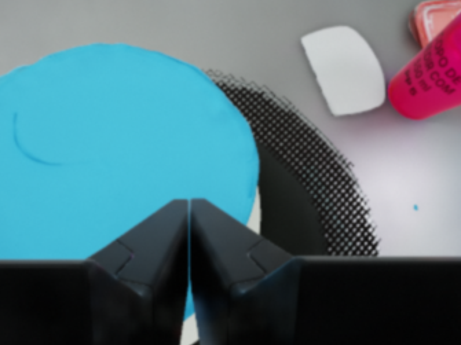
- Project the fingertip-to-white bowl scraper at (333, 68) vector onto the approach axis: how long is it? Answer in centimeters.
- The white bowl scraper at (333, 68) lies ahead of the gripper tips, along the gripper axis, by 36.1 cm.
- How far to go forward till I'm level with the black mesh disc at (286, 187)? Answer in centimeters.
- Projected onto the approach axis, the distance from the fingertips to the black mesh disc at (286, 187) comes to 18.4 cm.
- Given the wrist camera frame, should the end effector be moved up or down to point directly at the white bowl scraper at (333, 68)?
- Judging by the wrist camera, the tool tip reaches alignment with the white bowl scraper at (333, 68) by moving up.
- What's the straight-line gap from fingertip to the pink plastic cup at (441, 62)? Answer in centimeters.
- The distance separating the pink plastic cup at (441, 62) from the fingertips is 36.5 cm.
- Right or left: which way to slide the gripper toward the black mesh disc at (286, 187)?
- To grasp the black mesh disc at (286, 187), the jaws have to slide right.
- how far ahead of the gripper tips is the spot at (369, 113) along its axis
Answer in centimeters.
- To be level with the spot at (369, 113), the gripper must still advance 34.0 cm.
